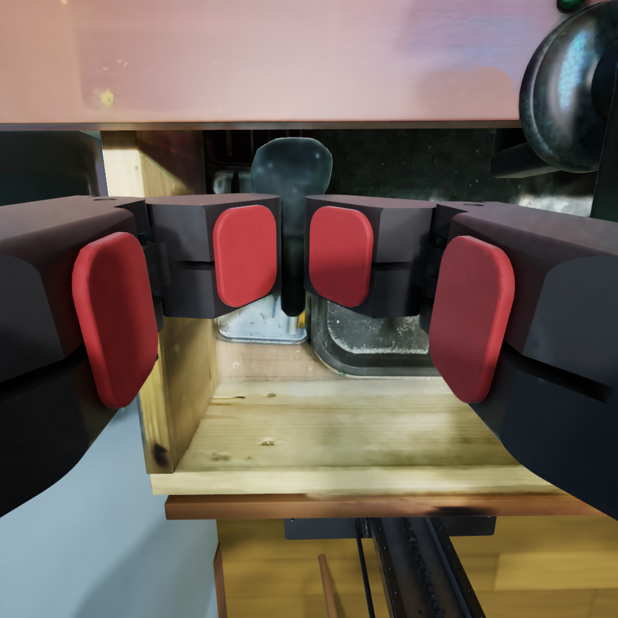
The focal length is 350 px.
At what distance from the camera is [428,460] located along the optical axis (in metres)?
0.294

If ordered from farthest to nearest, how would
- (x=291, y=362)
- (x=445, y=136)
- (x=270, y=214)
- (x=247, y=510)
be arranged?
(x=291, y=362) → (x=445, y=136) → (x=247, y=510) → (x=270, y=214)

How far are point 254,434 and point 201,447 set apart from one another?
0.048m

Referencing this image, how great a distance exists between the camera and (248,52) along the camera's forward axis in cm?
17.3

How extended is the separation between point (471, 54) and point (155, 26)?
15.7cm

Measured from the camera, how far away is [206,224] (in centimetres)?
10.7

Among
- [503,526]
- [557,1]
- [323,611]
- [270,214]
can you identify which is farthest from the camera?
[323,611]

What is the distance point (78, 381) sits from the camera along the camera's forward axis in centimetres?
6.0

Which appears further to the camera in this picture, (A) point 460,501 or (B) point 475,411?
(A) point 460,501

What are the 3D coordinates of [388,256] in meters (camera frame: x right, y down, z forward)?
(0.026, -0.017, 0.115)

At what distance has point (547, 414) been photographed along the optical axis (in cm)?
6.0

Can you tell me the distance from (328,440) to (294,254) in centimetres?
22.4

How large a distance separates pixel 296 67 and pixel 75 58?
4.33 inches

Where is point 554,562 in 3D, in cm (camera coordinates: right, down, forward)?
(98.1, 101.5, 139.0)

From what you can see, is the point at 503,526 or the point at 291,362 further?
the point at 503,526

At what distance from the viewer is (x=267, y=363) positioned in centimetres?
42.5

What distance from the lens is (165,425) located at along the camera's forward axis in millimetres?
272

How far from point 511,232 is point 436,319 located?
29 mm

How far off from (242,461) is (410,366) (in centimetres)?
22.0

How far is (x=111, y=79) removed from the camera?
0.574 ft

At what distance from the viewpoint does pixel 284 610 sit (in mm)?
1431

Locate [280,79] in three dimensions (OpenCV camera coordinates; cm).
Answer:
(-1.4, -11.6, 17.6)
